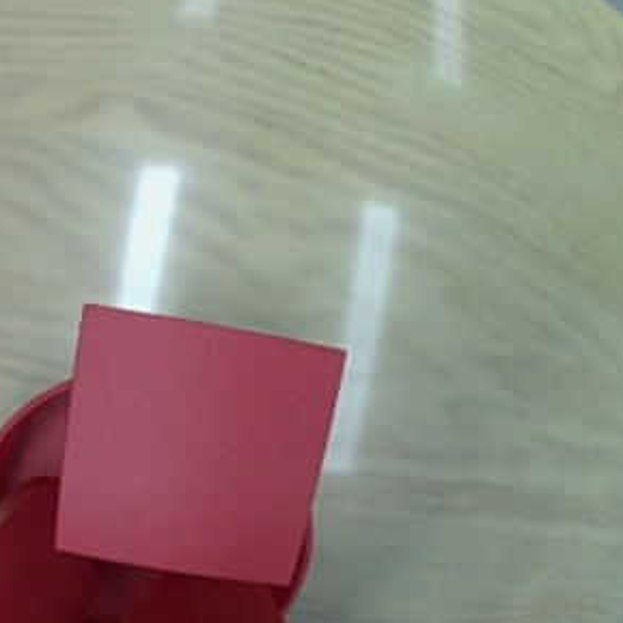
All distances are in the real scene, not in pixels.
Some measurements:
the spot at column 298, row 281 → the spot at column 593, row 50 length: 8 inches
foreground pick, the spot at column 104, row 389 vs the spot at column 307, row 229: the spot at column 104, row 389
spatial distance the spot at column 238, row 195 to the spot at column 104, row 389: 4 inches
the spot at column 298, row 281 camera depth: 6 inches
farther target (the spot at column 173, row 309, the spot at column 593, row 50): the spot at column 593, row 50
